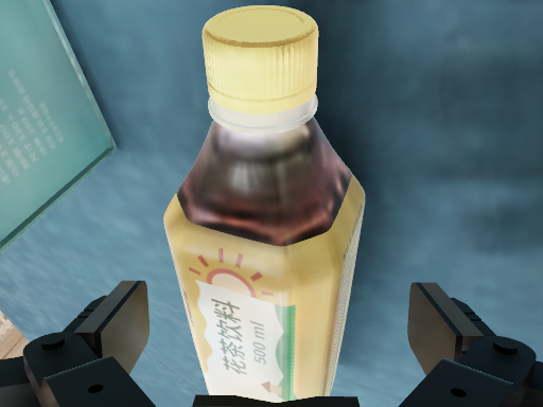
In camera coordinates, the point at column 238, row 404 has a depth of 8.2 cm.
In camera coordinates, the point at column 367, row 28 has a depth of 13.1 cm.
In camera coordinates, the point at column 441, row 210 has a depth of 16.3 cm.
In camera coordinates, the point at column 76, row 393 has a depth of 7.4 cm.
